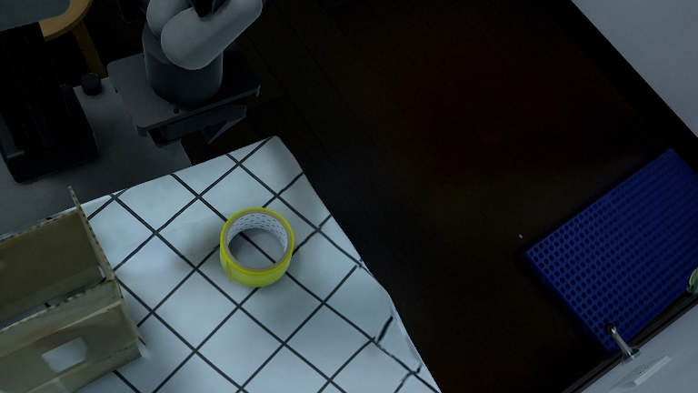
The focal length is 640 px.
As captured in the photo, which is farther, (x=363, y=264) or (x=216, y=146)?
(x=216, y=146)

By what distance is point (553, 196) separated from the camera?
165.4cm

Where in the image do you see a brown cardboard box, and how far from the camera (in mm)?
(88, 330), 618 mm

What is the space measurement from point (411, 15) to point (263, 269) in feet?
4.172

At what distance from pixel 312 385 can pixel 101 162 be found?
703mm

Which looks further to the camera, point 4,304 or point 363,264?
point 363,264

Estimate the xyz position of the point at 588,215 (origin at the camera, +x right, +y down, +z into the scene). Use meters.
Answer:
(0.606, 0.047, 1.613)

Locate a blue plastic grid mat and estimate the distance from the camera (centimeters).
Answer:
[649,246], 160.3 centimeters

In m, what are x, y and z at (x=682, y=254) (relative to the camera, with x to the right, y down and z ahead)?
(0.842, 0.146, 1.610)

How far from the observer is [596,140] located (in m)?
1.774

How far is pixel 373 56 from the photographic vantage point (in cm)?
176.4

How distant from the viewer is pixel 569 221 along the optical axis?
159.2 cm

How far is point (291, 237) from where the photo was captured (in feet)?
2.694

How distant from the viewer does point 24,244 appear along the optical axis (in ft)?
2.051

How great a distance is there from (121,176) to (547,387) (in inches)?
39.68

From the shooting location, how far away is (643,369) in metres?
1.055

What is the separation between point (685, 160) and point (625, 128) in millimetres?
183

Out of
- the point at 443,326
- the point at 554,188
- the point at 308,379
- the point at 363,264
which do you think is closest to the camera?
the point at 308,379

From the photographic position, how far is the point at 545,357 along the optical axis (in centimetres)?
144.1
